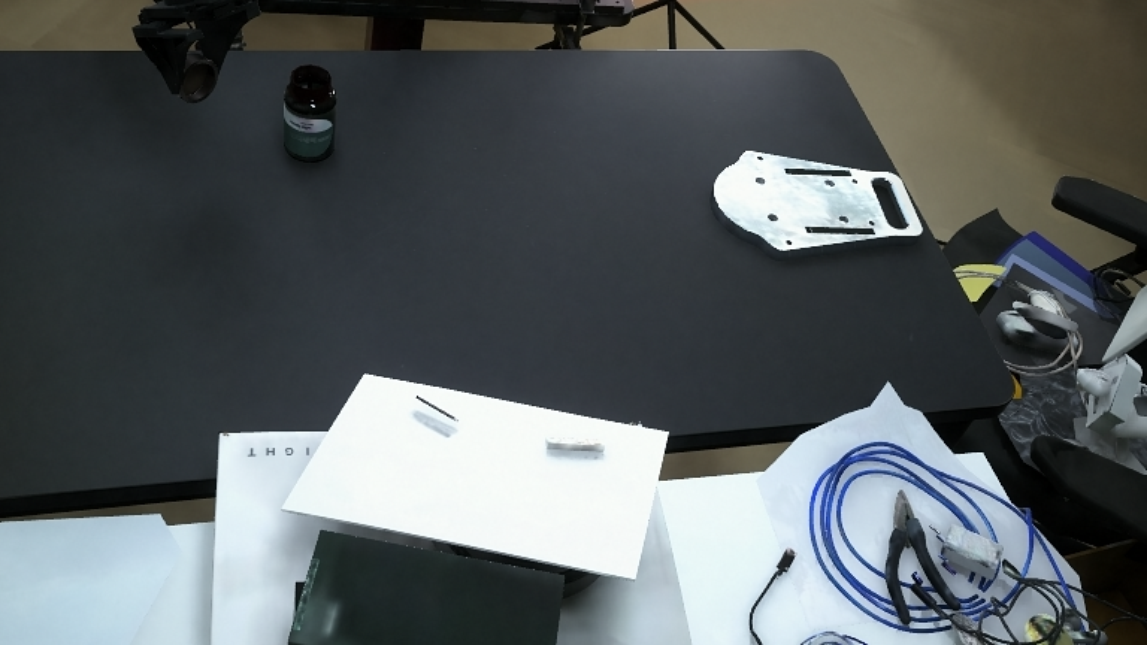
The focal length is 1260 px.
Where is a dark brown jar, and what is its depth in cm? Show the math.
Location: (317, 102)
Opposite edges: (309, 64), (309, 162)
Apparent size = 162 − 64 = 98 px
Actual size ≈ 12.2 cm
Distance = focal length × actual size ÷ apparent size = 1260 × 12.2 ÷ 98 = 156.9 cm
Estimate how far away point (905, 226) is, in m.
1.698
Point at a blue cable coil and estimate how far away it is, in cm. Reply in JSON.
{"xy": [856, 583], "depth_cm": 135.2}
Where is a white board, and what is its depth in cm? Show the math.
Location: (468, 456)
Opposite edges: (322, 441), (652, 507)
Apparent size = √((652 − 322)² + (507 − 441)²) = 337 px
Actual size ≈ 30.1 cm
Distance = focal length × actual size ÷ apparent size = 1260 × 30.1 ÷ 337 = 112.5 cm
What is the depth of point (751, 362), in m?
1.505
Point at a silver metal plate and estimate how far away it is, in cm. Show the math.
Location: (846, 206)
Opposite edges: (709, 197), (922, 230)
Apparent size = √((922 − 709)² + (230 − 197)²) = 216 px
Actual size ≈ 29.3 cm
Distance = focal length × actual size ÷ apparent size = 1260 × 29.3 ÷ 216 = 170.9 cm
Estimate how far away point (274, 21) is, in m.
2.941
